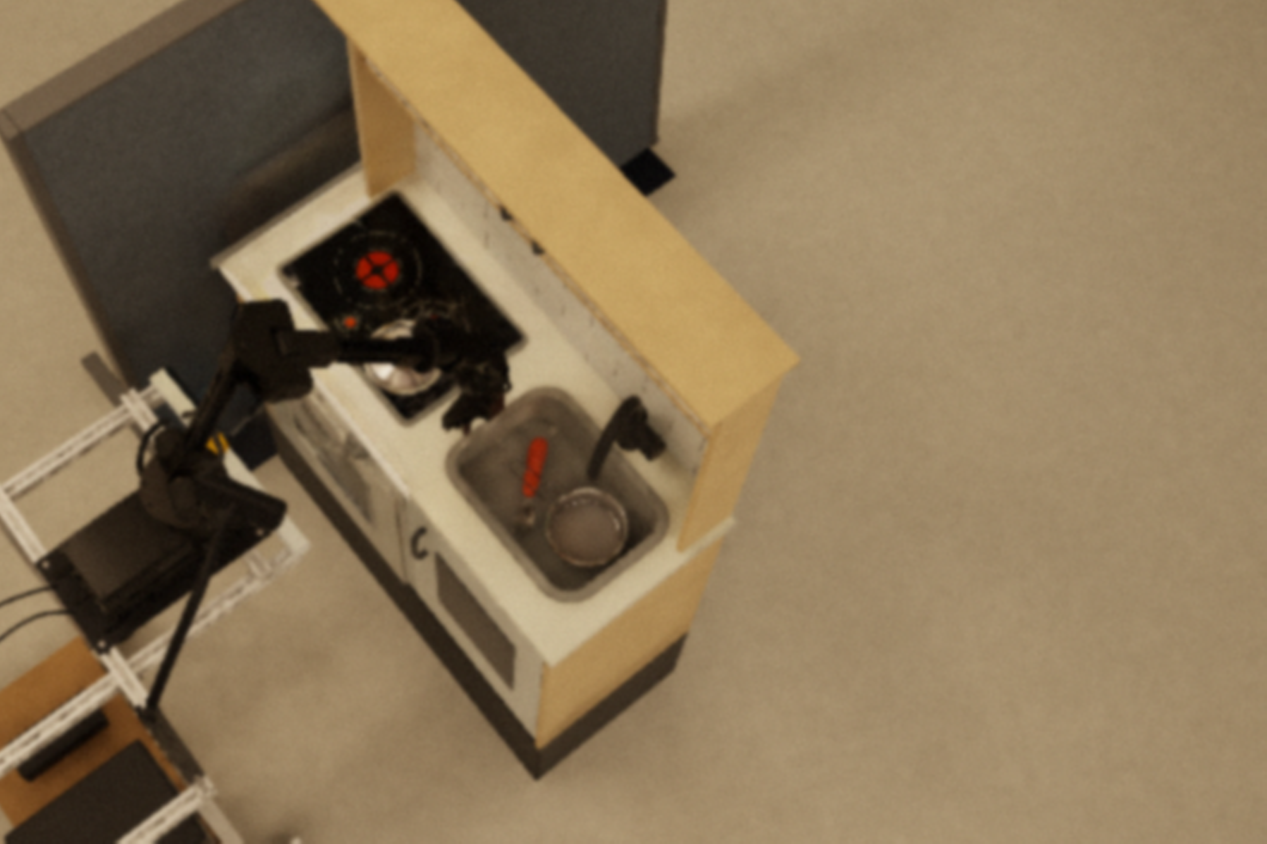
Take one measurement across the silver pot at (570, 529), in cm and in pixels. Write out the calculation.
True size ≈ 8.5 cm
Edges: (545, 525), (606, 492)
Size in pixels = sqrt((606 - 545)^2 + (525 - 492)^2) = 69 px
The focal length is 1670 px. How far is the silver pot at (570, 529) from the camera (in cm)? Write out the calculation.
Distance = focal length * true size / size in pixels = 1670 * 8.5 / 69 = 205.7 cm
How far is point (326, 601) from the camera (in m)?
2.621
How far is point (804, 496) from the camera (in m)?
2.705
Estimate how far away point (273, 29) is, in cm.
208.7
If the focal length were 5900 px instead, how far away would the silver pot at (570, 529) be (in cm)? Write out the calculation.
Distance = focal length * true size / size in pixels = 5900 * 8.5 / 69 = 726.8 cm
